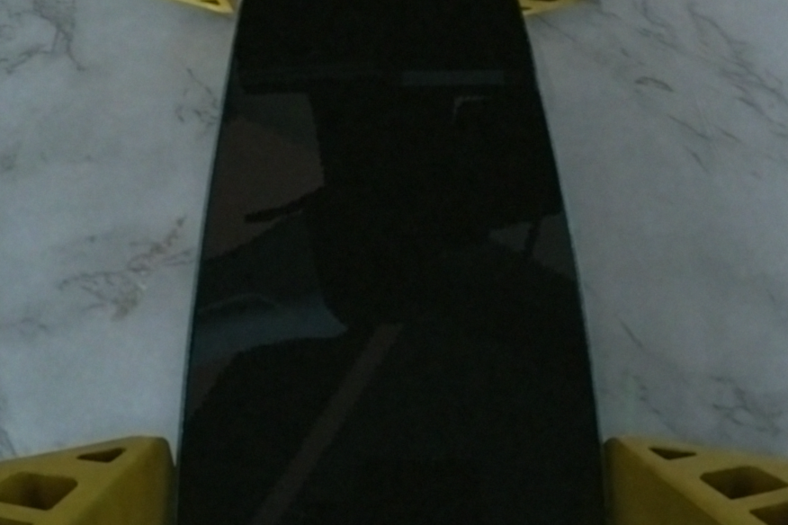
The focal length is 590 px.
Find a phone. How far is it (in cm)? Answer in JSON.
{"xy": [362, 245], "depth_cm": 10.7}
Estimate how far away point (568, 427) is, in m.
0.091
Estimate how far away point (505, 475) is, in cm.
8.8
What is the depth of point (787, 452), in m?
0.131
